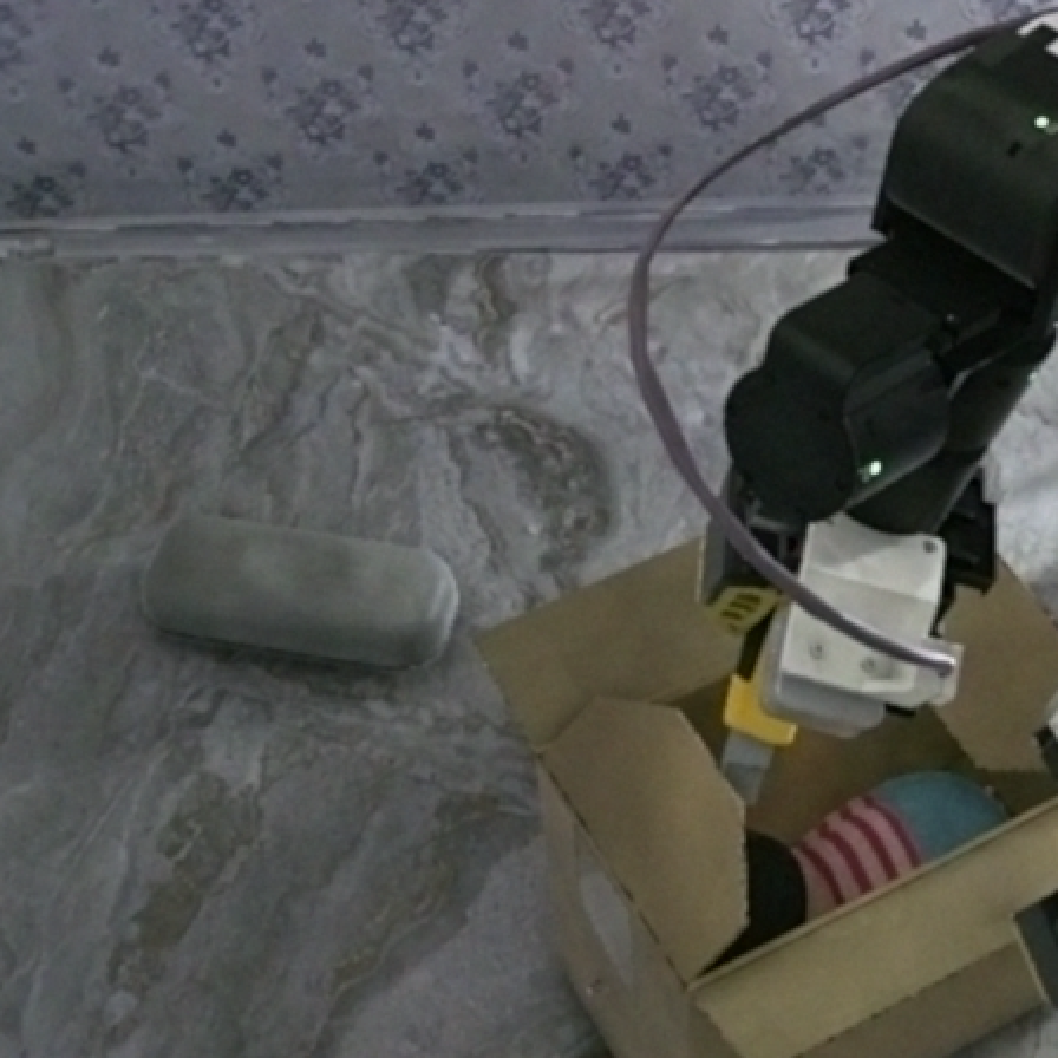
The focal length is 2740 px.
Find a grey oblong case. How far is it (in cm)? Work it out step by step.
Position in the image: (414, 596)
Edges: (146, 570), (454, 618)
Size in the image = sqrt((454 - 146)**2 + (618 - 570)**2) = 312 px
Actual size ~ 15.5 cm
Distance = focal length * actual size / size in the image = 2740 * 15.5 / 312 = 136.1 cm
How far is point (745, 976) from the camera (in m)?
1.07
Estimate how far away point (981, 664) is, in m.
1.18
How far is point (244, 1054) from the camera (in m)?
1.22
